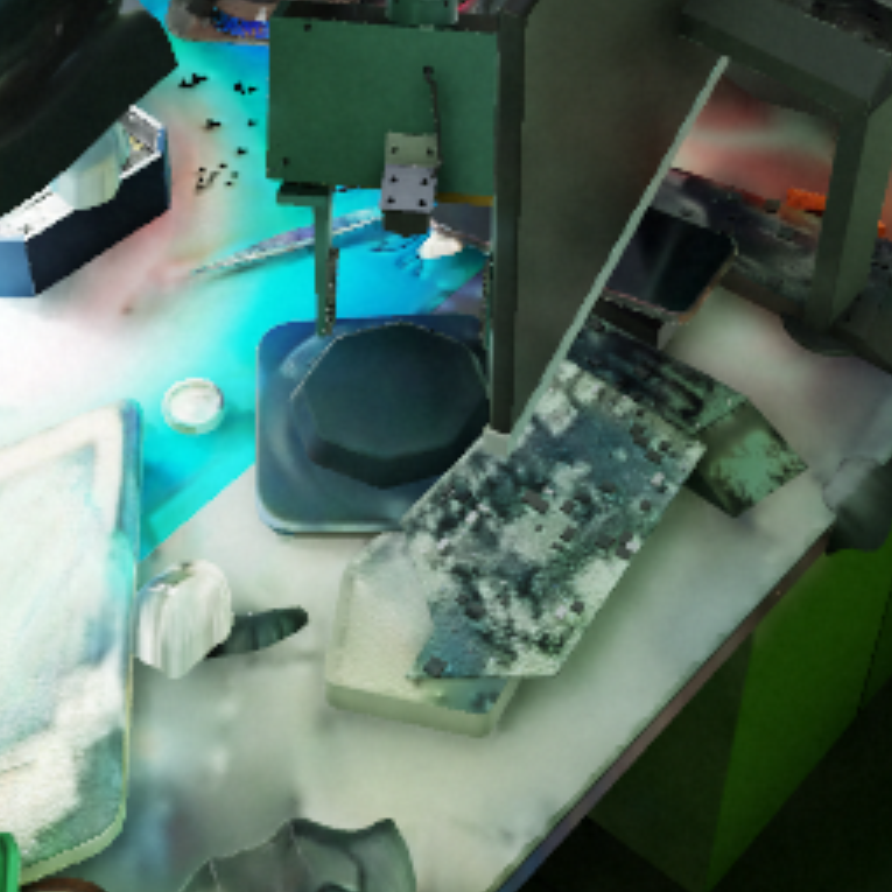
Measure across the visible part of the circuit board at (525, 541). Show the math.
Real size ≈ 10.9 cm
Edges: (436, 482), (608, 596)
Size in the image = √((608 − 436)² + (596 − 482)²) = 206 px
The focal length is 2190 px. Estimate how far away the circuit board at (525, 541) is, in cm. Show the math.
Distance = focal length × real size ÷ size in the image = 2190 × 10.9 ÷ 206 = 115.9 cm
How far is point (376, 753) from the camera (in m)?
1.040
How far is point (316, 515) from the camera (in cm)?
111.9
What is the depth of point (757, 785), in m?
1.795
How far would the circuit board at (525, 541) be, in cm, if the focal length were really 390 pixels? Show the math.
Distance = focal length × real size ÷ size in the image = 390 × 10.9 ÷ 206 = 20.6 cm
